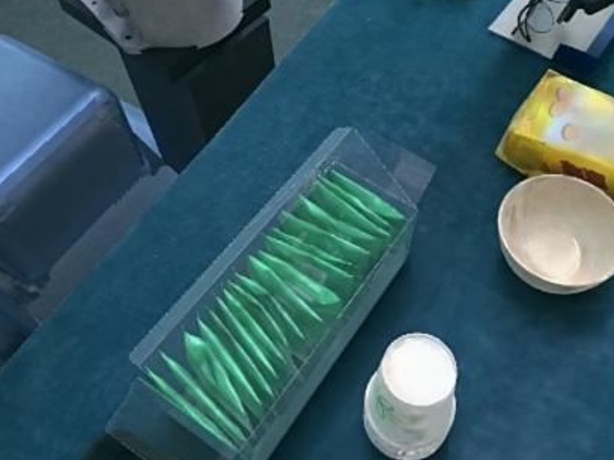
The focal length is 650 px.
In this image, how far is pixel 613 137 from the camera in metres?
0.62

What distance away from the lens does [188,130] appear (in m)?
0.89

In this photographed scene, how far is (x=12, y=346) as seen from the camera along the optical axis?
997mm

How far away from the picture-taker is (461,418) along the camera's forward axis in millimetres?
555

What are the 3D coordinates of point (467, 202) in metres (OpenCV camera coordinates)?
(0.166, -0.029, 0.664)

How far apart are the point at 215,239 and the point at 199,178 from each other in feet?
0.26

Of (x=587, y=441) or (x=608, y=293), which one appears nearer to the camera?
(x=587, y=441)

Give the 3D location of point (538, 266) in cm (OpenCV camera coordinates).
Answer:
(22.3, 3.6, 61.5)

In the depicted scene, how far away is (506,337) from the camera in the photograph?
58.8 cm

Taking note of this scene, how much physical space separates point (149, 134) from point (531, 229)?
0.76 meters

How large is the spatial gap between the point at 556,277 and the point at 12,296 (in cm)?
60.4

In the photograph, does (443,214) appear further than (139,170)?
No

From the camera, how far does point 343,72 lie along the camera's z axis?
76.5 cm

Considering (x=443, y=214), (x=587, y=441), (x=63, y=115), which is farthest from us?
(x=63, y=115)

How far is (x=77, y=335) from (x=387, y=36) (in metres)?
0.49

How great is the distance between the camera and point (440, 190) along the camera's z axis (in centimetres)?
67.3

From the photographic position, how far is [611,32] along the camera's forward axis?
73.2 cm
